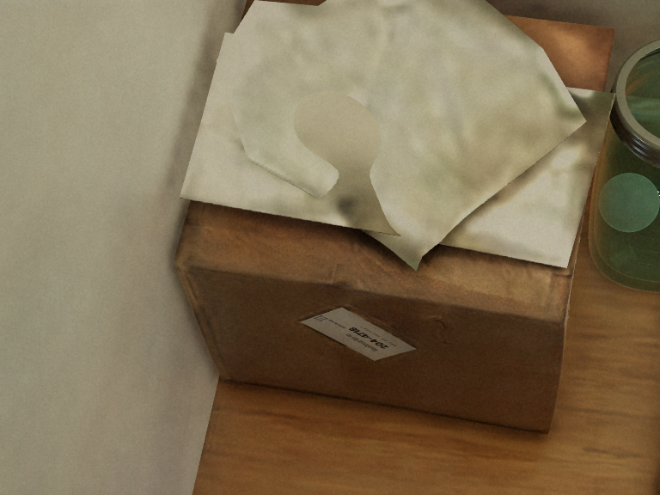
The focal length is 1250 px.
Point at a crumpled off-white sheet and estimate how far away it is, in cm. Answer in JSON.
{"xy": [448, 94], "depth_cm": 71.3}
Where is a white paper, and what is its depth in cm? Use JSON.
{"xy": [324, 117], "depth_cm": 70.8}
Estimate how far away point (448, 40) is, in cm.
72.5
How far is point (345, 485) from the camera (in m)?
0.798
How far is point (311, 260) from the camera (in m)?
0.691
